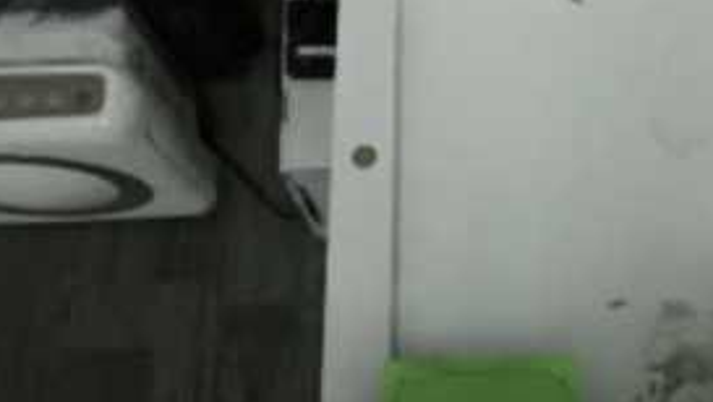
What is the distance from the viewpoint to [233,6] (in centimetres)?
161.2

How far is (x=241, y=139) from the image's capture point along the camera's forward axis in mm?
1737

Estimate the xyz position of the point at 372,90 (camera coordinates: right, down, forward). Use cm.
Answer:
(0.3, -2.3, 19.5)

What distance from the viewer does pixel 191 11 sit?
160.2 centimetres

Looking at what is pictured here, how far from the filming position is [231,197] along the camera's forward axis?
1705 mm

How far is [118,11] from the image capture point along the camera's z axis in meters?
1.383

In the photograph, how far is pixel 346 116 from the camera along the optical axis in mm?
194

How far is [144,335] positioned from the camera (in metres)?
1.647

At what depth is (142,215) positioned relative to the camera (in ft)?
5.426

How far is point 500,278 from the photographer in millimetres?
181

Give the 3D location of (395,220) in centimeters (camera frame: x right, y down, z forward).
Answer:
(0.8, 0.4, 18.7)
